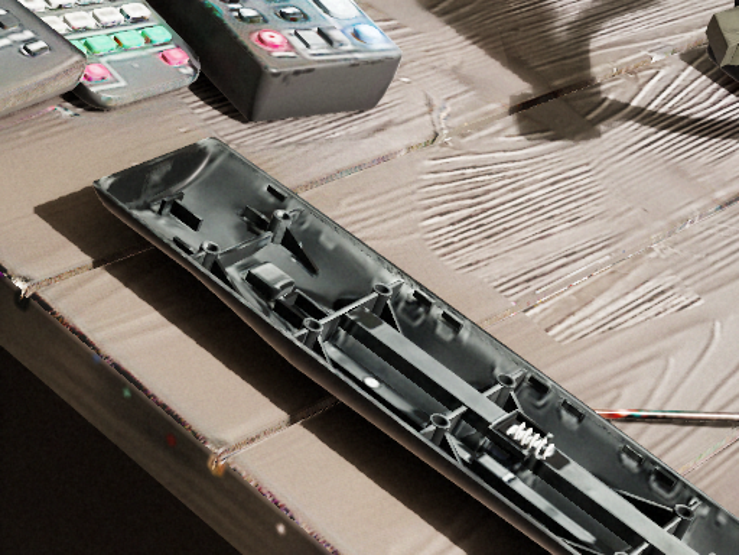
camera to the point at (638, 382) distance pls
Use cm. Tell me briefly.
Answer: Roughly 51.9 cm.
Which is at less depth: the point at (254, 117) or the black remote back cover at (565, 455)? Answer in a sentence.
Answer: Pretty sure it's the black remote back cover at (565, 455).
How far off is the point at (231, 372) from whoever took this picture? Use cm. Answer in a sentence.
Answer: I'd say 46.8 cm.
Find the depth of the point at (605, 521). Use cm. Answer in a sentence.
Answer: The camera is 45.1 cm from the point at (605, 521).
